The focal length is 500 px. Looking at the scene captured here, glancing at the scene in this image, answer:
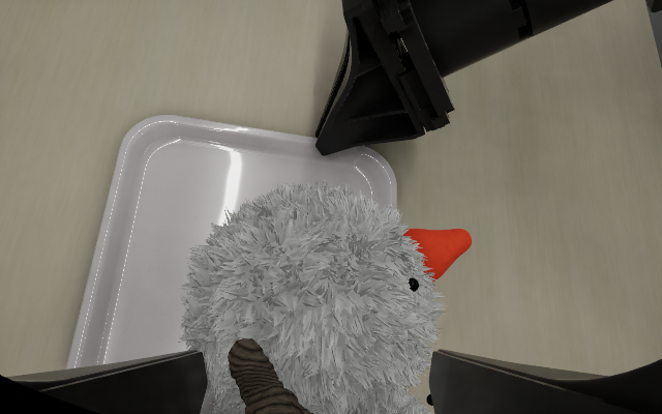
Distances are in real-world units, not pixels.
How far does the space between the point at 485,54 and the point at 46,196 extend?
29.1 cm

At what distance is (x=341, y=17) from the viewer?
445 millimetres

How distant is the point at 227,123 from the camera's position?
0.362m

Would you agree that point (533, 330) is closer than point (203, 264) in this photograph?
No

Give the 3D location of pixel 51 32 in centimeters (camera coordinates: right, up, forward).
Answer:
(-20.8, 13.0, 37.2)

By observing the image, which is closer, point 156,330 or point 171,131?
point 156,330

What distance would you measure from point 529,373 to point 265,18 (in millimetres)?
406

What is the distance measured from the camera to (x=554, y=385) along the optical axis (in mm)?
63

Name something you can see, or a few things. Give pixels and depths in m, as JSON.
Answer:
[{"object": "plush snowman", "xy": [349, 276], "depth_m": 0.175}]

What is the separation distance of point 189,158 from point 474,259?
0.733 feet

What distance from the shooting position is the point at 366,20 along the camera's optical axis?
0.898ft

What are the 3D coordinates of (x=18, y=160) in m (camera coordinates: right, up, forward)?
(-0.206, 0.030, 0.330)

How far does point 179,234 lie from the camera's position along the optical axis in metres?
0.332

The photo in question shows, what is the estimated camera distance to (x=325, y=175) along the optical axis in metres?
0.375

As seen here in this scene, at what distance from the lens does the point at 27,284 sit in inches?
11.92

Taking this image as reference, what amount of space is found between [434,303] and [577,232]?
0.870 feet

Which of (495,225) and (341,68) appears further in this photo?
(495,225)

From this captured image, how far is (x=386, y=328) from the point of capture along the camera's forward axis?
0.560 feet
